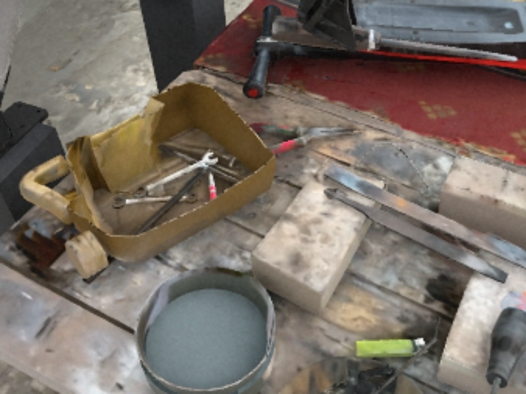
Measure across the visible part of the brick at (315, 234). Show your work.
Actual size ≈ 10.4 cm
Edges: (281, 215), (352, 255)
Size in pixels = √((352 − 281)² + (255 − 215)²) = 81 px
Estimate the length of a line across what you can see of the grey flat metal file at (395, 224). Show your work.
Actual size ≈ 24.6 cm
Edges: (325, 189), (505, 279)
Size in pixels = √((505 − 325)² + (279 − 189)²) = 201 px
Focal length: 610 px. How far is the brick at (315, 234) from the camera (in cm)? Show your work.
Depth = focal length × actual size / size in pixels = 610 × 10.4 / 81 = 78.3 cm
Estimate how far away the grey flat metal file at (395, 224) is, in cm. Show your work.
Depth = focal length × actual size / size in pixels = 610 × 24.6 / 201 = 74.7 cm
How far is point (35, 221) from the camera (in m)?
0.864
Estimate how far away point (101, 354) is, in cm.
71.3
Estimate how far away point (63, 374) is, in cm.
69.7
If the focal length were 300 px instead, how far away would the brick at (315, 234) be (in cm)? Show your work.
Depth = focal length × actual size / size in pixels = 300 × 10.4 / 81 = 38.5 cm
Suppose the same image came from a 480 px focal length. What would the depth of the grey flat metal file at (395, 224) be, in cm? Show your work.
Depth = focal length × actual size / size in pixels = 480 × 24.6 / 201 = 58.7 cm
